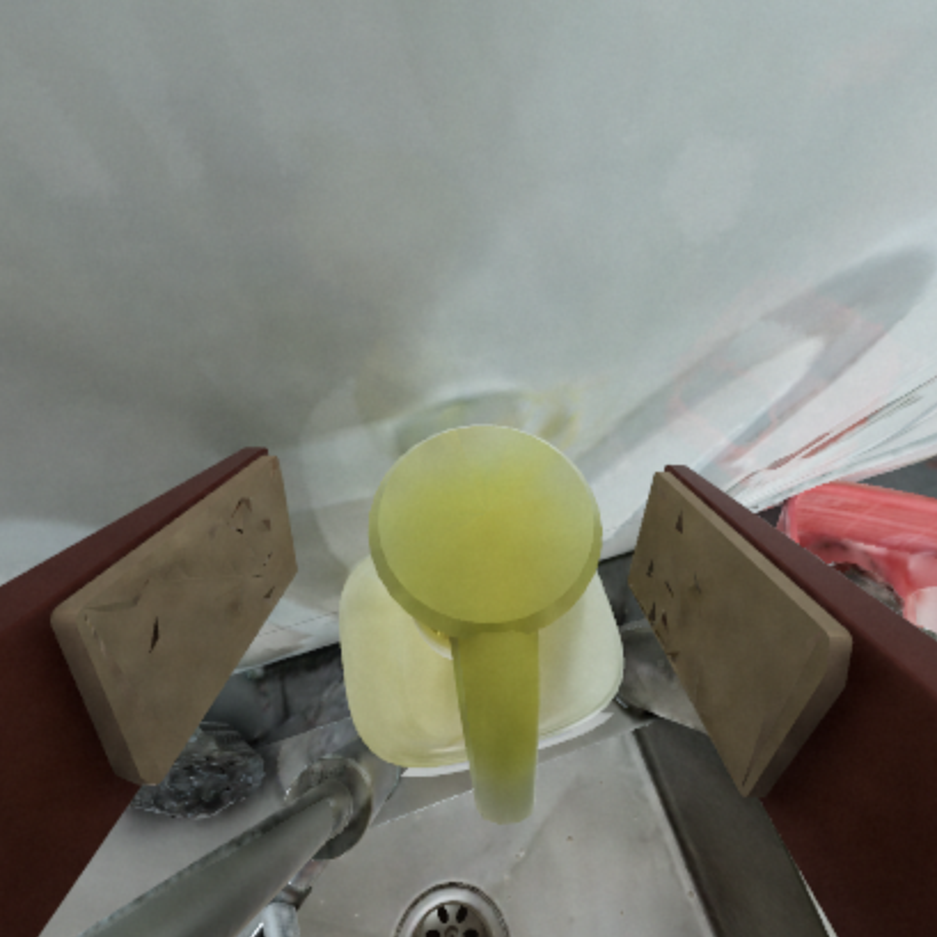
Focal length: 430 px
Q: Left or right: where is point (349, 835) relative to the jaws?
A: left
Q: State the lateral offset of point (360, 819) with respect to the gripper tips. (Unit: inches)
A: left by 2.2 inches
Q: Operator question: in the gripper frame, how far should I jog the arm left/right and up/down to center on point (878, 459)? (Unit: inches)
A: right by 9.9 inches, down by 2.1 inches
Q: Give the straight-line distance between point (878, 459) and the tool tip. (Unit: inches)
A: 12.6 inches
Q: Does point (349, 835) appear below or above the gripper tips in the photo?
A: below
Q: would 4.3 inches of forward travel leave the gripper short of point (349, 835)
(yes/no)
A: no
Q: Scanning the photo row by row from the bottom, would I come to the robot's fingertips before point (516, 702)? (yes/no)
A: no
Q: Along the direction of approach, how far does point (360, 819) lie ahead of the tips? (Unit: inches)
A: 2.2 inches
